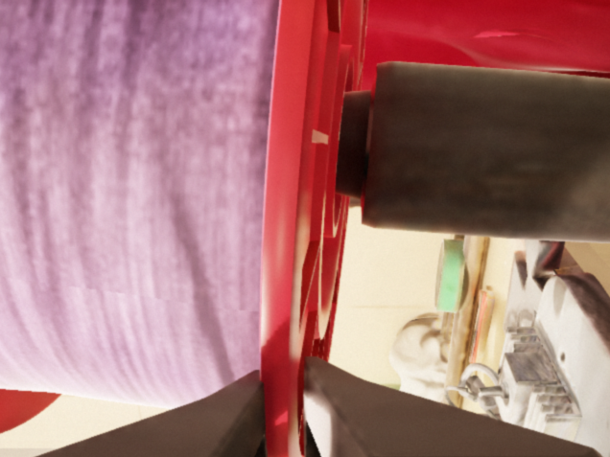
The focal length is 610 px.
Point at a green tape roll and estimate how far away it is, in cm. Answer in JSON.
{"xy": [445, 287], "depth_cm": 68.4}
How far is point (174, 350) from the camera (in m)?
0.124
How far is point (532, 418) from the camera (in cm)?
38.1
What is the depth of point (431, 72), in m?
0.163
